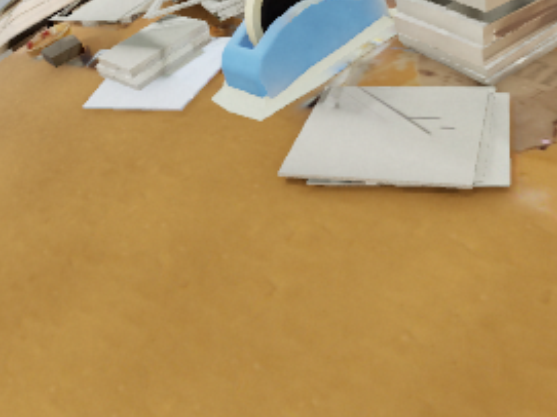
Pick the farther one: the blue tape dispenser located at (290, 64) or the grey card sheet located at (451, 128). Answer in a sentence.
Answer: My answer is the blue tape dispenser.
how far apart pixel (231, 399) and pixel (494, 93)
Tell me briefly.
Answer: Roughly 32.4 cm.
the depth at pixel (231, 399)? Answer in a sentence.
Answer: The camera is 31.5 cm from pixel (231, 399).
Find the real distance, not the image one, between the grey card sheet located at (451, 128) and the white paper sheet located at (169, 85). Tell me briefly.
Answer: About 33.8 cm apart.
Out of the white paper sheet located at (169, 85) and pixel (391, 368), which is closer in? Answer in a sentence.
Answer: The closer one is pixel (391, 368).
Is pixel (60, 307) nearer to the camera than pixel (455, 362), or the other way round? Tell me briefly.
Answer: Should be pixel (455, 362).
